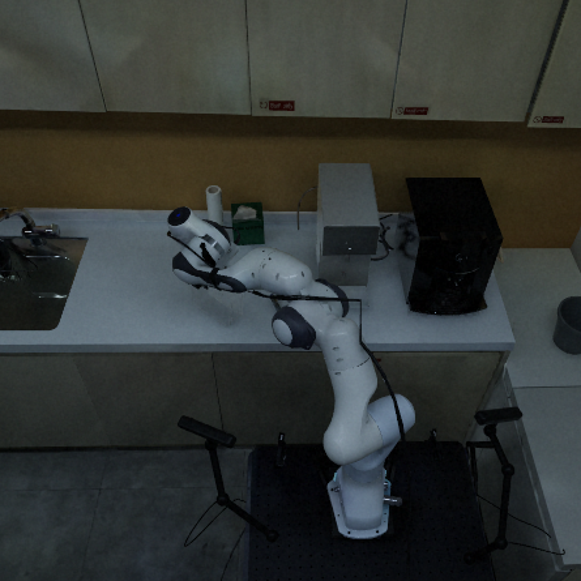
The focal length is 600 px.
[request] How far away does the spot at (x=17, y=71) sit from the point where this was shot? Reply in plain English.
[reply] 1.66m.
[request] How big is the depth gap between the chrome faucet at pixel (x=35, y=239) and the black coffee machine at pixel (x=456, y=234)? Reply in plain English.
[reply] by 0.43m
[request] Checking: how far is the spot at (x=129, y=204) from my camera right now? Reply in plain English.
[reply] It's 2.40m away.
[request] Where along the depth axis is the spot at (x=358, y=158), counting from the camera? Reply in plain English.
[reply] It's about 2.23m away.
